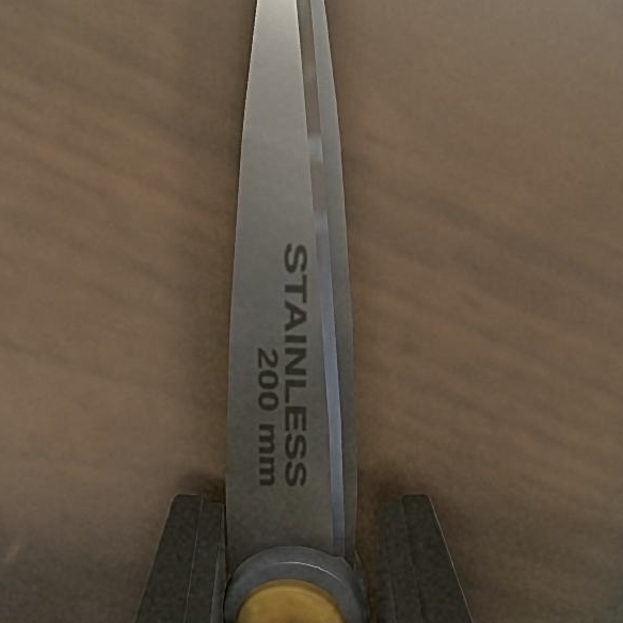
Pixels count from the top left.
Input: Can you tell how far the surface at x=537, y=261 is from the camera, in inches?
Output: 6.0 inches
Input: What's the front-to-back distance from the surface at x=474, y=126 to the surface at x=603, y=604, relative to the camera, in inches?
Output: 1.2 inches
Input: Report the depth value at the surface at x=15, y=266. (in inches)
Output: 6.0 inches
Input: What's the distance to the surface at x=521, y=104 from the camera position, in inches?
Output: 5.7 inches
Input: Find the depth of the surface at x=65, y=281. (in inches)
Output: 6.0 inches
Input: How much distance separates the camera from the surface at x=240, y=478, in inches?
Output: 5.5 inches
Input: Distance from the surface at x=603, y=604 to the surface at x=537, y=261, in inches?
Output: 2.4 inches
